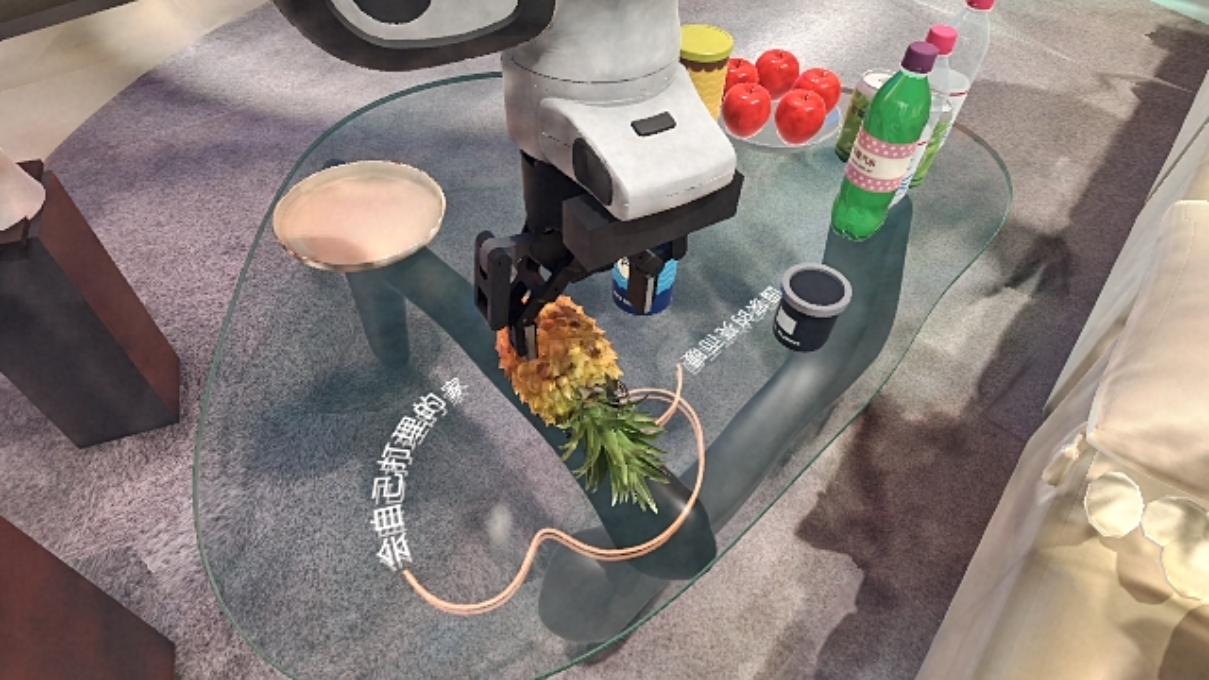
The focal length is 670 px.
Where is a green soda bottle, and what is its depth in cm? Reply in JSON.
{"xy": [903, 110], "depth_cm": 69.5}
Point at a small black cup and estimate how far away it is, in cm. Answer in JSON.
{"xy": [826, 293], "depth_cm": 67.3}
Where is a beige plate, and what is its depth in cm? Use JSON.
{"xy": [380, 218], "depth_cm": 81.6}
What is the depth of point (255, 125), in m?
1.656
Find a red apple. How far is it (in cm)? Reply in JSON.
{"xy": [752, 102], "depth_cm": 91.3}
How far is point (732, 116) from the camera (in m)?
0.929
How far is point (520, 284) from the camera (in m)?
0.430
